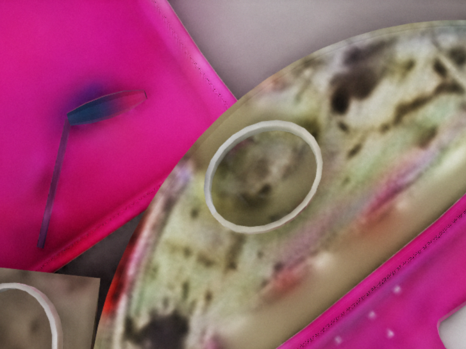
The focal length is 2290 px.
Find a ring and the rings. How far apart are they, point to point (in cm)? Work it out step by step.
Ring: pixel (225, 148), depth ≈ 61.9 cm
Rings: pixel (54, 330), depth ≈ 63.2 cm
Offset in the image plane ≈ 6.9 cm
Depth offset = 63.2 - 61.9 = 1.3 cm
Straight-line distance = √(offset in the image plane² + depth offset²) = √(6.9² + 1.3²) = 7.0 cm
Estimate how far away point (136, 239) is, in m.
0.635
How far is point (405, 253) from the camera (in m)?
0.606
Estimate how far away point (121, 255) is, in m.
0.684
